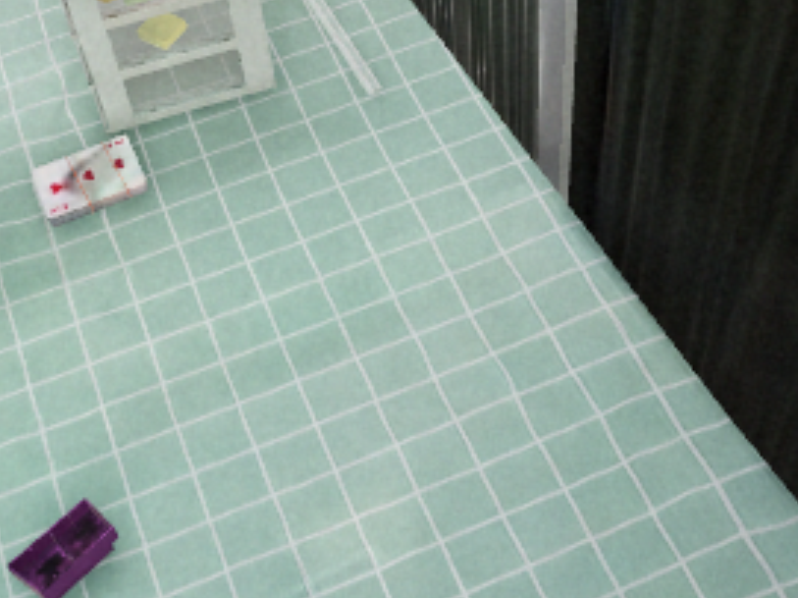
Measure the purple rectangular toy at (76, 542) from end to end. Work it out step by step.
Physical span ~ 6.3 cm
Edges: (29, 585), (103, 518)
Span in the image = sqrt((103 - 29)**2 + (585 - 518)**2) = 100 px
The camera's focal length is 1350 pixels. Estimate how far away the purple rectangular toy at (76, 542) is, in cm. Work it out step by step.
Distance from the camera = focal length * physical span / span in the image = 1350 * 6.3 / 100 = 85.0 cm
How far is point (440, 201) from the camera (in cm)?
108.4
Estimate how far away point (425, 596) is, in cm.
88.8
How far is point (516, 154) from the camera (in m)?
1.107
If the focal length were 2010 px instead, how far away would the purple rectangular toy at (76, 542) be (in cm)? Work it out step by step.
Distance from the camera = focal length * physical span / span in the image = 2010 * 6.3 / 100 = 126.6 cm
